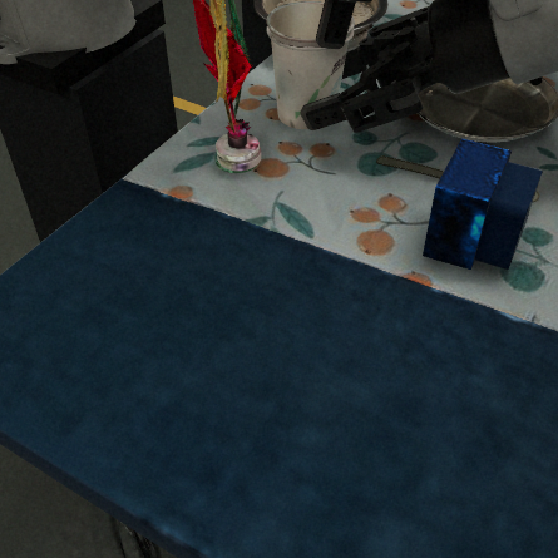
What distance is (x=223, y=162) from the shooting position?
22.87 inches

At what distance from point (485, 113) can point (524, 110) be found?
0.120 feet

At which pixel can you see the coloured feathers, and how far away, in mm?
(228, 63), 533 mm

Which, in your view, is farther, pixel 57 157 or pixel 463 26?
pixel 57 157

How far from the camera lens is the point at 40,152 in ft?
2.584

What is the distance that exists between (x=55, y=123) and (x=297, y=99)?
0.922ft

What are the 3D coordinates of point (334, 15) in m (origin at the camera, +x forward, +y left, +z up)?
(0.528, -0.041, 0.194)

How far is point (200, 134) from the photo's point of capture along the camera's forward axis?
2.055 feet

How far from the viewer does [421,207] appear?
21.74 inches

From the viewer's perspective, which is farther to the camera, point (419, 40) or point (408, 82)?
point (419, 40)

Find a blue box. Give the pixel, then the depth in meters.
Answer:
(473, 228), 0.476 meters

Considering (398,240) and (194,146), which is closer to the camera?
(398,240)

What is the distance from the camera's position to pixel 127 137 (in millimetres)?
779

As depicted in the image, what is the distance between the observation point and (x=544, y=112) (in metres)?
0.639

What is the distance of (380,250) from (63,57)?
1.233ft

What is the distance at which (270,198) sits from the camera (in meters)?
0.562

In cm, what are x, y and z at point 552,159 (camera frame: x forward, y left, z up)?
(59.5, -23.1, 10.0)

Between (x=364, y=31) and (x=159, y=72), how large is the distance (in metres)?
0.233

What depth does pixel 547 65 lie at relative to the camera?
524 millimetres
